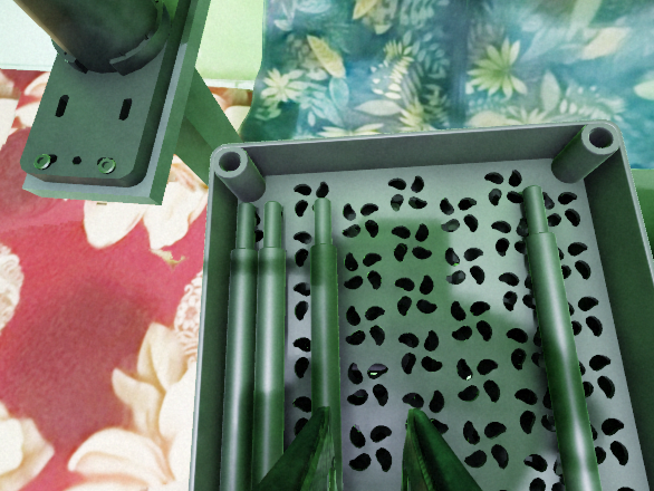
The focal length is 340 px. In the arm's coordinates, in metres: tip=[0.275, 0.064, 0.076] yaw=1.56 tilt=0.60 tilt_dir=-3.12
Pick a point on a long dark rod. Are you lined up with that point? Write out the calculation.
Long dark rod: pixel (567, 369)
Spot straight below the gripper: (369, 401)
Offset right in the image ≈ 0.076 m
Offset up in the image ≈ 0.015 m
Image right, in the arm's axes = (cos(yaw), sin(yaw)) = (cos(1.56), sin(1.56)) = (0.011, 1.000)
Image up, in the arm's axes = (-sin(yaw), cos(yaw)) = (-1.000, 0.011)
Move = offset right × image right + offset up × image up = 0.076 × (0.011, 1.000) + 0.015 × (-1.000, 0.011) = (-0.014, 0.076) m
New position = tip + move = (0.275, 0.064) + (-0.014, 0.076) = (0.261, 0.140) m
Distance to move = √((-0.014)² + 0.076²) = 0.077 m
Lined up (within 0.02 m)? 0.077 ≥ 0.02, so no
